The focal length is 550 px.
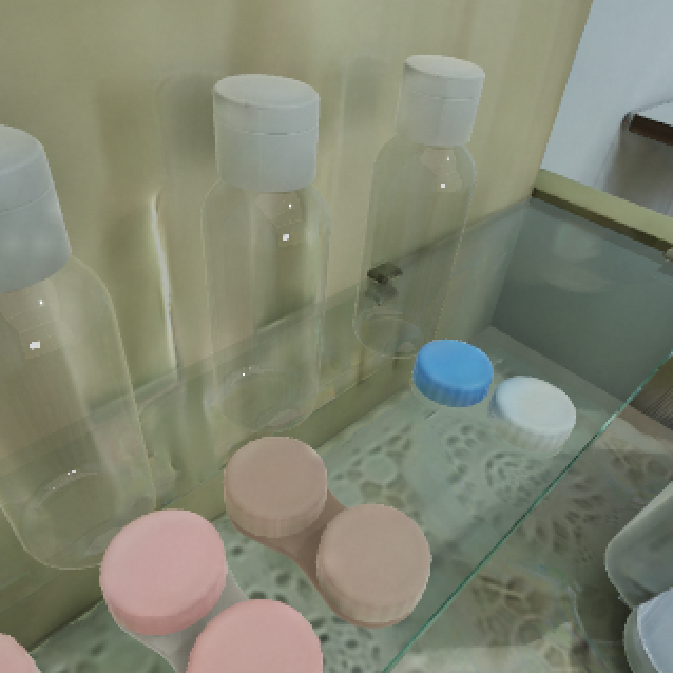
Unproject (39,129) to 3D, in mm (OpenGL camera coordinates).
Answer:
(-64, 44, -125)

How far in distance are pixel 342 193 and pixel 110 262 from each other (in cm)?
9.0

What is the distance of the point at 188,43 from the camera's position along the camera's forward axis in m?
0.140

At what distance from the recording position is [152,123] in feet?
0.467

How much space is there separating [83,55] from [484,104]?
0.577 ft

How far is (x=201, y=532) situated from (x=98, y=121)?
97mm

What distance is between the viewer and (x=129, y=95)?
135 mm

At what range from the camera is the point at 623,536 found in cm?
19.0

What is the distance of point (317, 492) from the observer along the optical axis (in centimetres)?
13.6

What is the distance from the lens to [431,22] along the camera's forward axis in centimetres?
19.8

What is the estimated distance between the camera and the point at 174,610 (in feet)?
0.362

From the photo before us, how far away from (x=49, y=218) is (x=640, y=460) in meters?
0.312

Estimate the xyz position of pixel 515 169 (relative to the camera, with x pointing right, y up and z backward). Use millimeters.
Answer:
(97, 88, -301)

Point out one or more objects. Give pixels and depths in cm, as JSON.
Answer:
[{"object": "travel bottle", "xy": [279, 370], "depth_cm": 14.9}]

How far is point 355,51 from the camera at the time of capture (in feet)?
0.589

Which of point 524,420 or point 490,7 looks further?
point 490,7
